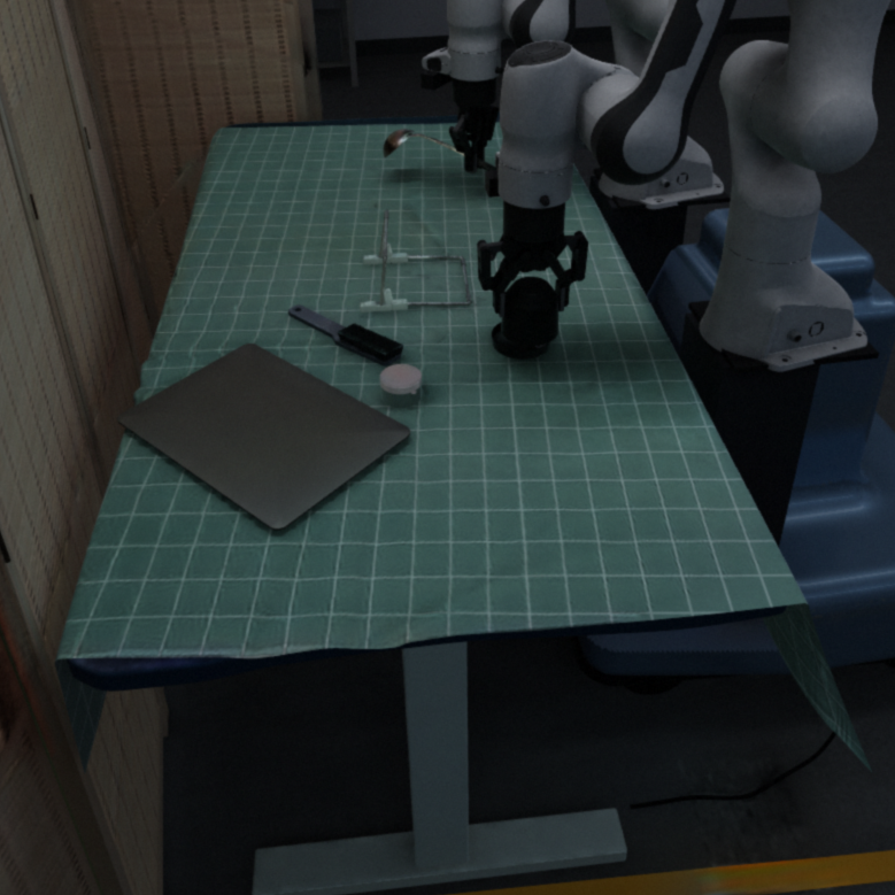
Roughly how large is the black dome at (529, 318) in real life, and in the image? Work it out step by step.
Physical size ≈ 8.9 cm
Edge pixels: (529, 277), (529, 345)
Apparent size = 345 − 277 = 68 px
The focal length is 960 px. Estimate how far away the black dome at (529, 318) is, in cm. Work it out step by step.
Depth = focal length × physical size ÷ apparent size = 960 × 8.9 ÷ 68 = 125.6 cm
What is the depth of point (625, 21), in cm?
160.2
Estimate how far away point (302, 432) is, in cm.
114.3
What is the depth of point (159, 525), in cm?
103.4
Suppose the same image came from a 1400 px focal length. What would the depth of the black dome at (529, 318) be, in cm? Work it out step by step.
Depth = focal length × physical size ÷ apparent size = 1400 × 8.9 ÷ 68 = 183.2 cm
